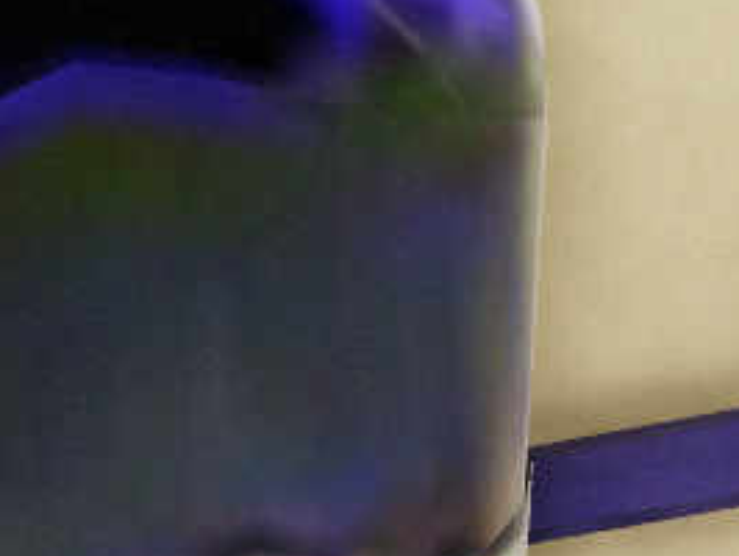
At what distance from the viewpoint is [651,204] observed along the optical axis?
11.1cm

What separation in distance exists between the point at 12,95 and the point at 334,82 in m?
0.012

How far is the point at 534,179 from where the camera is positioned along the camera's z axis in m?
0.090

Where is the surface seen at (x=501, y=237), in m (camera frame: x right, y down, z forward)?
(0.005, -0.002, 0.088)

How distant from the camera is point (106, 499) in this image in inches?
3.47

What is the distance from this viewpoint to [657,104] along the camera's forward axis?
10.8 cm

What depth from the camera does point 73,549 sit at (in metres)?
0.089

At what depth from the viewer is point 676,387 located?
116 millimetres

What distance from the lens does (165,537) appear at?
89mm

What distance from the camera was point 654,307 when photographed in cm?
11.4

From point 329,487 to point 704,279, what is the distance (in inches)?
1.26

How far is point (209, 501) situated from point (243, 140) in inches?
0.66

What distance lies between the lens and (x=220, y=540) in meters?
0.089

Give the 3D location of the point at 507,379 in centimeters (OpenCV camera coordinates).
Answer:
(0.6, 0.4, 9.3)

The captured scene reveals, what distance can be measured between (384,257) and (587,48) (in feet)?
0.086

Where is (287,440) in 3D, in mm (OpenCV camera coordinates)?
(-3, 7, 87)
